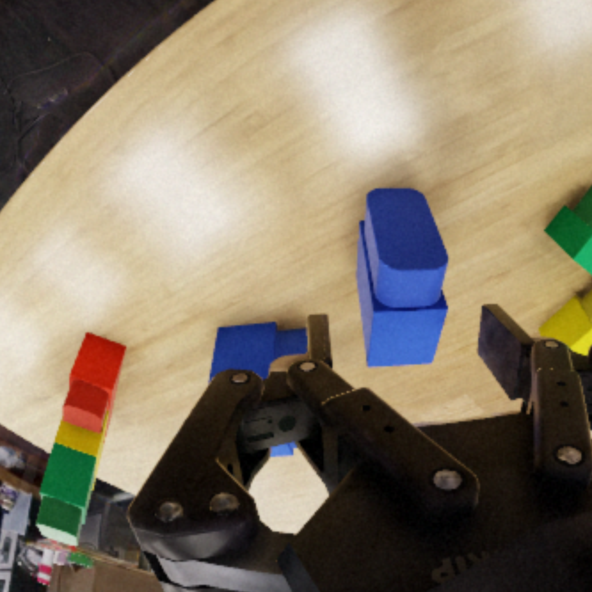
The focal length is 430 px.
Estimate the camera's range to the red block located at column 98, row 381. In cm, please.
around 26.6 cm
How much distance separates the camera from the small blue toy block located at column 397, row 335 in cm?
around 17.9 cm
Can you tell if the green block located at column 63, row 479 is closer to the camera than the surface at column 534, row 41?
no
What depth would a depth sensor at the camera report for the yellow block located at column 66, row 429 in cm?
around 26.2 cm
